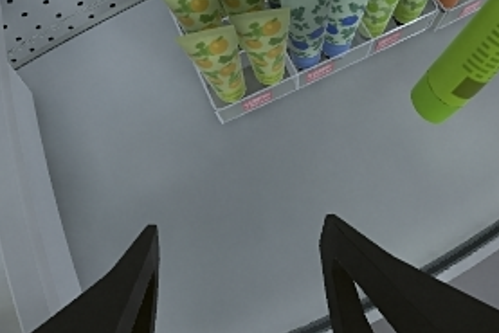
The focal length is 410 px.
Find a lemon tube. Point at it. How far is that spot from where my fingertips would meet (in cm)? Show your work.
Where the fingertips would meet: at (241, 234), depth ≈ 12.9 cm
Lemon tube: at (186, 4), depth ≈ 26.5 cm
Ahead = object depth − fingertip depth = 26.5 − 12.9 = 13.6 cm
Right of the fingertips ≈ -2.3 cm
Down from the fingertips ≈ -11.1 cm
Distance = √(ahead² + right² + down²) = √(13.6² + (-2.3)² + (-11.1)²) = 17.7 cm
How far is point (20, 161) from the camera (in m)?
0.241
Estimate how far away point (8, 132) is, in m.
0.243
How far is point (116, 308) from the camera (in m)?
0.076
